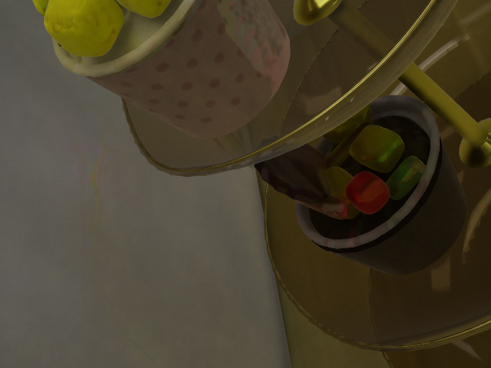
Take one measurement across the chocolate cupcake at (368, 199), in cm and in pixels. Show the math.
True size ≈ 6.3 cm
Edges: (305, 234), (448, 157)
Size in the image = √((448 - 305)² + (234 - 157)²) = 162 px
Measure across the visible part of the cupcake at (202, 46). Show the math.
True size ≈ 7.5 cm
Edges: (53, 46), (289, 46)
Size in the image = 289 - 53 = 236 px
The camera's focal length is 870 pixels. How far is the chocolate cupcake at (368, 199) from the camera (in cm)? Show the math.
Distance = focal length × true size / size in the image = 870 × 6.3 / 162 = 33.8 cm
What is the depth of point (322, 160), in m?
0.347
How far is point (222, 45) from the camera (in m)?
0.259
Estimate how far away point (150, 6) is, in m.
0.240
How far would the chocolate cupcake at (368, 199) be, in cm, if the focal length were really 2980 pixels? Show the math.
Distance = focal length × true size / size in the image = 2980 × 6.3 / 162 = 115.9 cm
